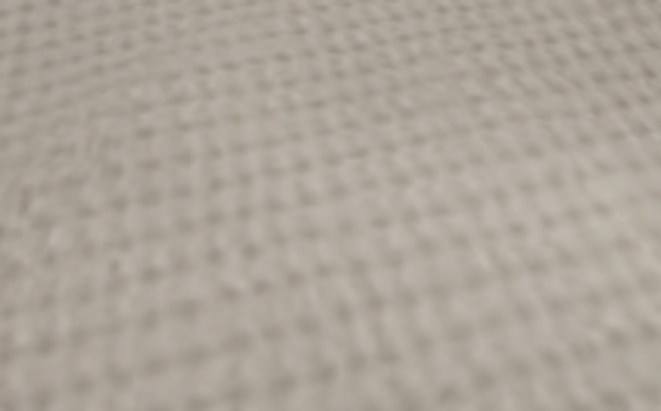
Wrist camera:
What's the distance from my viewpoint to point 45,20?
The camera is 20.7 centimetres from point 45,20.
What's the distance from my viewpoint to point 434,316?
The camera is 12.8 centimetres from point 434,316.
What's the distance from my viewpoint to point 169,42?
The camera is 19.4 centimetres from point 169,42.
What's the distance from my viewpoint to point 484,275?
The camera is 13.3 centimetres from point 484,275.
